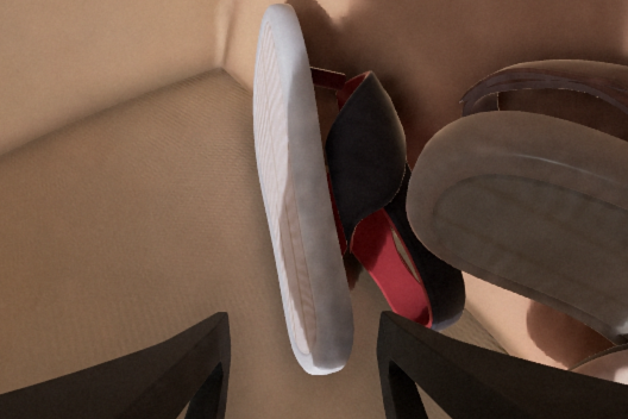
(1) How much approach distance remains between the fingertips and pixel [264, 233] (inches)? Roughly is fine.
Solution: 2
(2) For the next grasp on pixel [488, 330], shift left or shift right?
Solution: right
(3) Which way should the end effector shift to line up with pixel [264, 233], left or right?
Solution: left
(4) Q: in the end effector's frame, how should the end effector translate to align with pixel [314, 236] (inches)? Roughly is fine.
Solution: 0 right and 1 up
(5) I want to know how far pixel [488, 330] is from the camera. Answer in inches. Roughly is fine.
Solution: 6
